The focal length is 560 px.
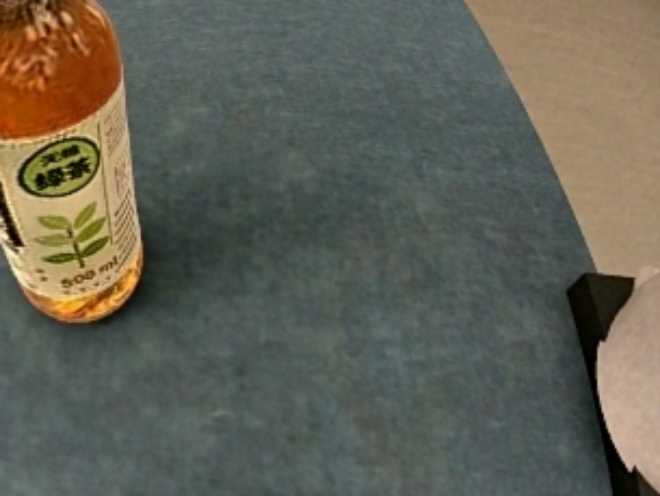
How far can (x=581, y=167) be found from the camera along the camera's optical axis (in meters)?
1.663

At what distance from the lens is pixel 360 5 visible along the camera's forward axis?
0.492m

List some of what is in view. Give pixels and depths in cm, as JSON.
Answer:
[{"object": "amber drink bottle", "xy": [50, 87], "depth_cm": 14.8}]

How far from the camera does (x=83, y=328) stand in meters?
0.259

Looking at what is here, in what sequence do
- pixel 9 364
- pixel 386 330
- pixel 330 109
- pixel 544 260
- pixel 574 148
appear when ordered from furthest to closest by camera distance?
1. pixel 574 148
2. pixel 330 109
3. pixel 544 260
4. pixel 386 330
5. pixel 9 364

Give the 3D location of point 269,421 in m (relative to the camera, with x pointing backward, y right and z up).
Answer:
(-0.253, -0.028, -0.082)

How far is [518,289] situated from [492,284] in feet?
0.061

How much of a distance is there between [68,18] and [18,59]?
0.066 ft

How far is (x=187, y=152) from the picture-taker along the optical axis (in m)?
0.340

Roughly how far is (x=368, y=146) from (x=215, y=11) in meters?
0.191

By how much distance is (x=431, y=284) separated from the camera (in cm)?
32.0

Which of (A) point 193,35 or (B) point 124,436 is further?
(A) point 193,35

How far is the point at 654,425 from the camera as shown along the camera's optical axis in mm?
245

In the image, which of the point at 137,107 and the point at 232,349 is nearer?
the point at 232,349

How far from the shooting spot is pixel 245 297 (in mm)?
289

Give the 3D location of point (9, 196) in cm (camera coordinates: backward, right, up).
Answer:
(-17.4, -11.2, 2.1)

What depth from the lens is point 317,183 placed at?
346 mm

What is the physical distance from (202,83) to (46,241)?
0.717 ft
